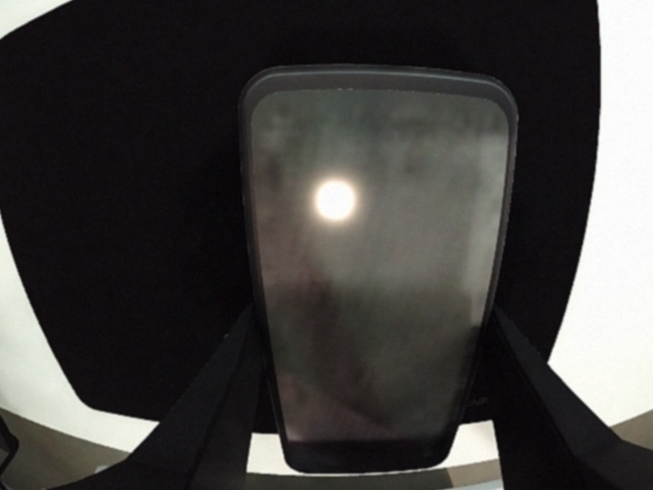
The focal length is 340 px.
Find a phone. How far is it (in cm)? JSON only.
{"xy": [418, 171], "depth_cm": 8.4}
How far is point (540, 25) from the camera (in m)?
0.110
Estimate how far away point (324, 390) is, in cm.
11.2
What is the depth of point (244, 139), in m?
0.080
